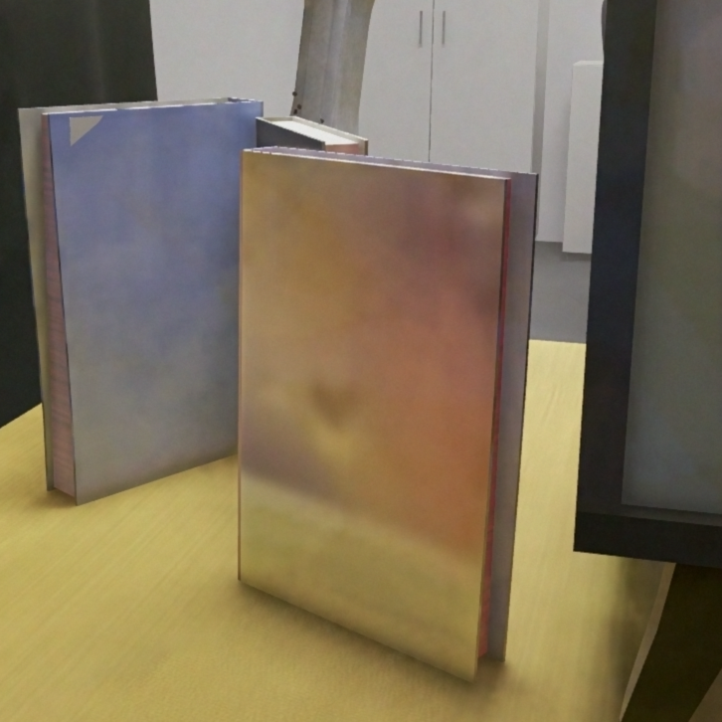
the spot at (561, 388) vs the spot at (520, 432) closest:
The spot at (520, 432).
the spot at (649, 367) depth value:
0.42 meters.
the spot at (107, 704) depth from viewpoint:
0.55 meters.
measured depth of the spot at (343, 564):
0.61 meters.
